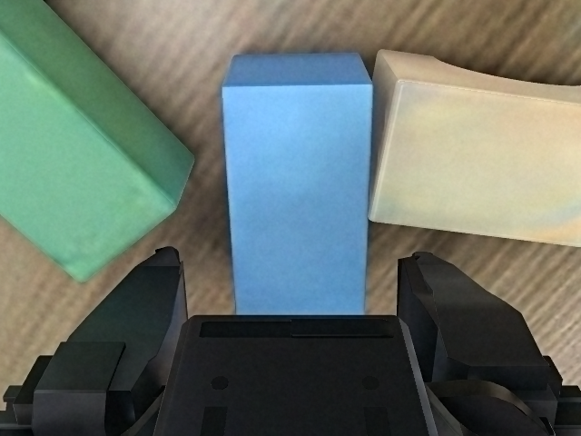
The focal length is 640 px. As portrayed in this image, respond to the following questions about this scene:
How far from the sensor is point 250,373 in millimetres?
69

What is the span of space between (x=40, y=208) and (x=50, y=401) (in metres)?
0.04

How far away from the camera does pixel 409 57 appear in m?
0.14

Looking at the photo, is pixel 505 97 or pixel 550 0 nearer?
pixel 505 97

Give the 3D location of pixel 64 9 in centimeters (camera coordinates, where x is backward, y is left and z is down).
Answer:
(-14.0, 4.9, -4.6)

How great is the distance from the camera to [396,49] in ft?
0.47

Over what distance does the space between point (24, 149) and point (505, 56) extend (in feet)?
0.34

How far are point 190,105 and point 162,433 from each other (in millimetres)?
100

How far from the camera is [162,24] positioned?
14.1 centimetres

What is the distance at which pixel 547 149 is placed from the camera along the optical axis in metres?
0.12

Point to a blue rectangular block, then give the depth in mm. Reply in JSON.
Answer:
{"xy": [276, 178], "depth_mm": 127}

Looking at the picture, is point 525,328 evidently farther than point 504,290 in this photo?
No

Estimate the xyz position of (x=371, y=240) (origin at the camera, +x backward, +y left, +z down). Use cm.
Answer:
(-16.4, -2.1, 0.6)

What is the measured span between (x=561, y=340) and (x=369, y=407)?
0.437ft

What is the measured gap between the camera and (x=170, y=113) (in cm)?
15.0

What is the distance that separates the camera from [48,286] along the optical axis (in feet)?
0.56

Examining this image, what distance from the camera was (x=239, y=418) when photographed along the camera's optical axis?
63mm

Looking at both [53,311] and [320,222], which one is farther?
[53,311]
